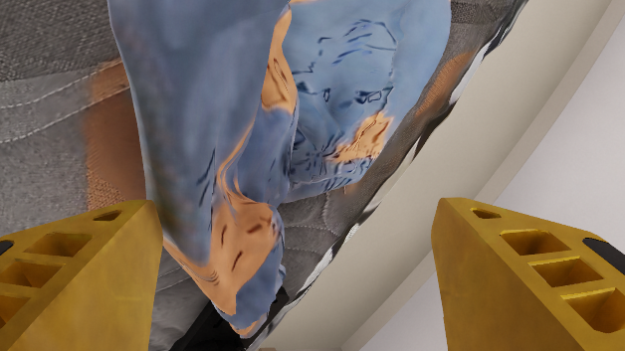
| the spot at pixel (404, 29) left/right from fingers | right by 0.07 metres |
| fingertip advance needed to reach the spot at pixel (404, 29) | 0.19 metres |
